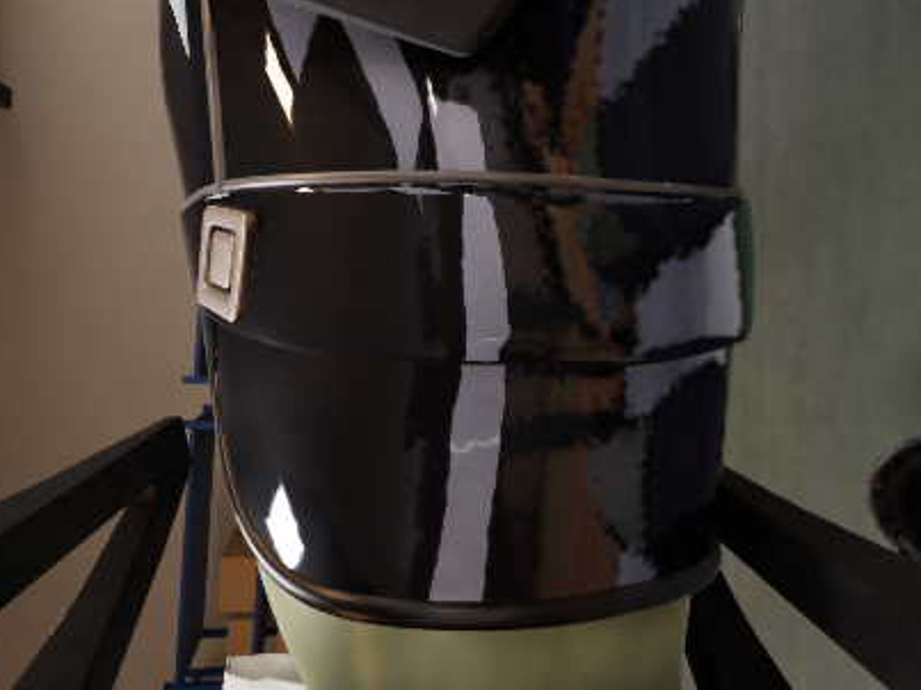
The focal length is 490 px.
TCP lateral offset to point (915,149) ... 20 centimeters to the right
point (871,318) distance from fingertips ... 23 centimeters
point (915,149) height off gripper centerline, wrist view ... 4 centimeters up
point (915,149) offset from the jaw tips along pointing direction ... 13 centimeters
